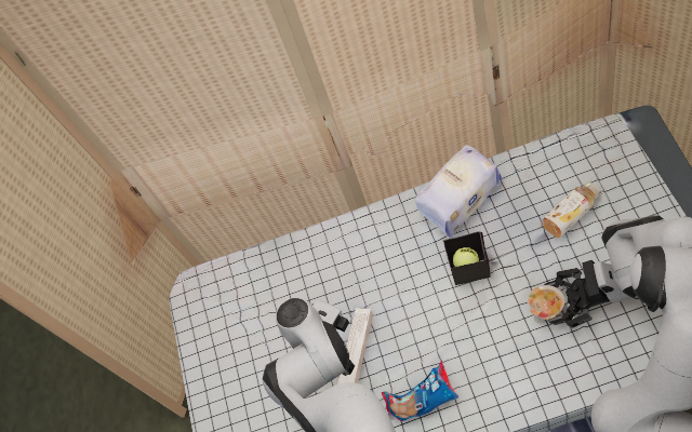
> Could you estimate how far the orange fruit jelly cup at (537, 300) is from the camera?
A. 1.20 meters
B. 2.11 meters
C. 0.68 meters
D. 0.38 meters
B
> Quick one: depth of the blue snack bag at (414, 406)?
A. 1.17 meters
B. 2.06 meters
B
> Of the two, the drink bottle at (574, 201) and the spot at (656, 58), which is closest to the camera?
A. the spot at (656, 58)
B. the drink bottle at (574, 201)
B
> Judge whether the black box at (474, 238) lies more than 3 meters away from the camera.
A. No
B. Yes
A
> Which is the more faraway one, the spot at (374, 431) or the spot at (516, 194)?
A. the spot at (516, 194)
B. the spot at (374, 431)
A
